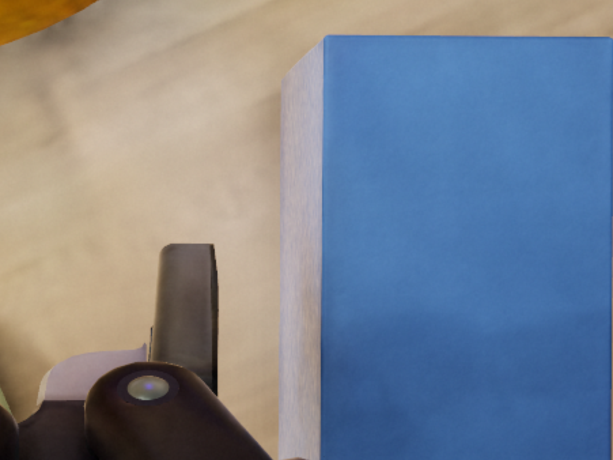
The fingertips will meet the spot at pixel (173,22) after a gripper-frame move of 0.036 m left, 0.023 m up and 0.069 m forward.
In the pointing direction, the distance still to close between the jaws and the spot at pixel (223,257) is 0.054 m.
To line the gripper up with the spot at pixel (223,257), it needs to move 0.027 m left.
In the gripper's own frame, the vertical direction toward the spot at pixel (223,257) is down.
